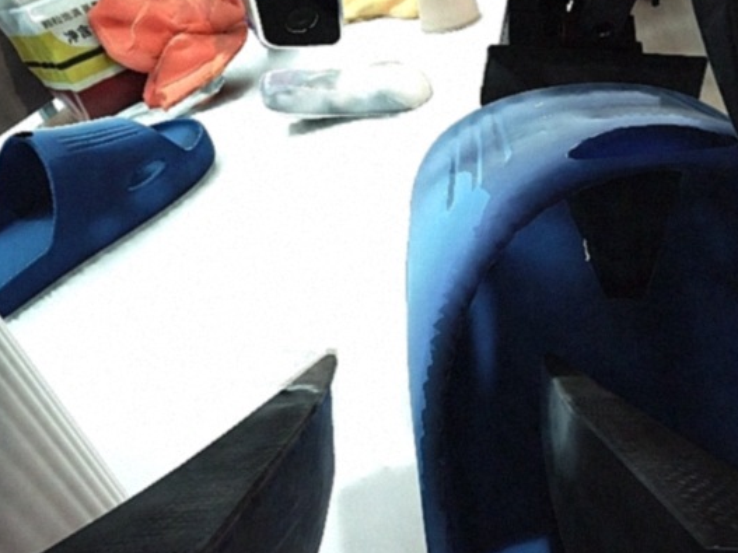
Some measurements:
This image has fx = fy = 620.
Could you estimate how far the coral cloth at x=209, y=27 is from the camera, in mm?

~700 mm

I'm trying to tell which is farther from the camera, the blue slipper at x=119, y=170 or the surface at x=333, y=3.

The blue slipper at x=119, y=170

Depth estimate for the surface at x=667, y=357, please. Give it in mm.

~141 mm

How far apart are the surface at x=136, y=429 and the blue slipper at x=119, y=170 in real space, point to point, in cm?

~24.0 cm

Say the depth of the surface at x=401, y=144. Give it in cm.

~49.6 cm

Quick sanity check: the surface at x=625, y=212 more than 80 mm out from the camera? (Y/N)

Y

